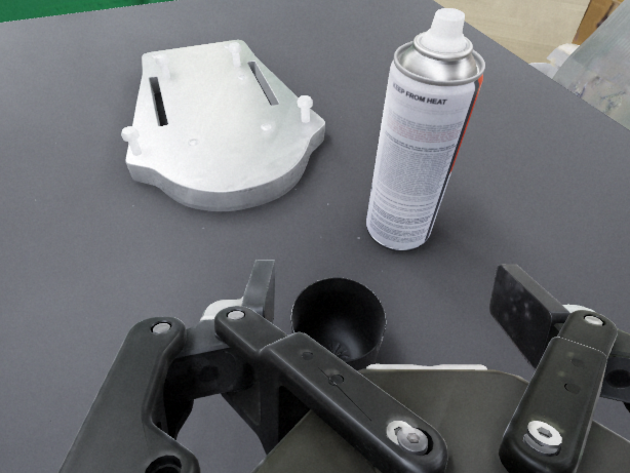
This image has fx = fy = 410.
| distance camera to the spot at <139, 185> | 36.8 cm. |
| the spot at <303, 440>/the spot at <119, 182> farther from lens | The spot at <119, 182>. |
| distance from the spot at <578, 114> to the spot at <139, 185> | 46.7 cm. |
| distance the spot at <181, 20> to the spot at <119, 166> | 33.8 cm. |
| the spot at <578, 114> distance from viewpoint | 45.1 cm. |
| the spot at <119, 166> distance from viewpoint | 38.4 cm. |
